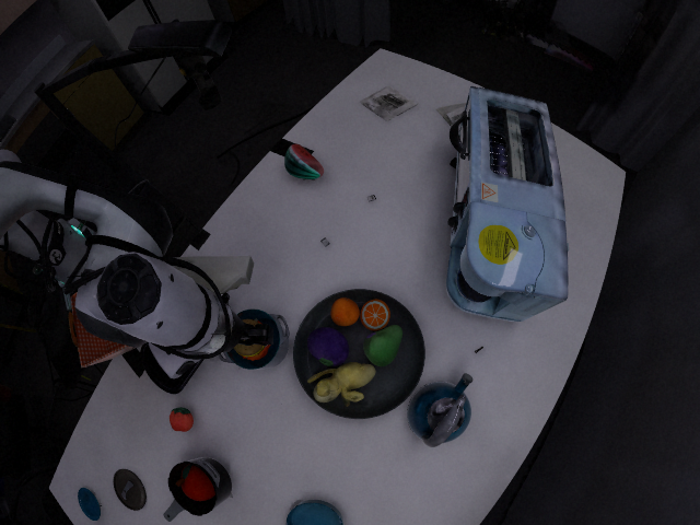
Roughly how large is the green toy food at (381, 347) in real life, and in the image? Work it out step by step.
Real size ~ 7.2 cm
Opposite edges: (365, 354), (401, 340)
Size in pixels = sqrt((401 - 365)**2 + (354 - 340)**2) = 39 px
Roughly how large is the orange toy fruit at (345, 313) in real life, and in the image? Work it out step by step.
Real size ~ 5.4 cm
Opposite edges: (345, 297), (345, 325)
Size in pixels = 325 - 297 = 28 px
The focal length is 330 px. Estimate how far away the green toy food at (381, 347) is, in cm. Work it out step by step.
Depth = focal length * real size / size in pixels = 330 * 7.2 / 39 = 60.9 cm
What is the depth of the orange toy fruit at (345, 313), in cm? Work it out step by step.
Depth = focal length * real size / size in pixels = 330 * 5.4 / 28 = 63.6 cm
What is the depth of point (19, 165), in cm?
21.1
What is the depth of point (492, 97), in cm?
58.3
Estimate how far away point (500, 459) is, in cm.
52.3
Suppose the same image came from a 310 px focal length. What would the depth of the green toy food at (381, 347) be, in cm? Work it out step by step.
Depth = focal length * real size / size in pixels = 310 * 7.2 / 39 = 57.2 cm
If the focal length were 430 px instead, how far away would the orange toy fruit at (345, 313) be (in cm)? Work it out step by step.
Depth = focal length * real size / size in pixels = 430 * 5.4 / 28 = 82.9 cm
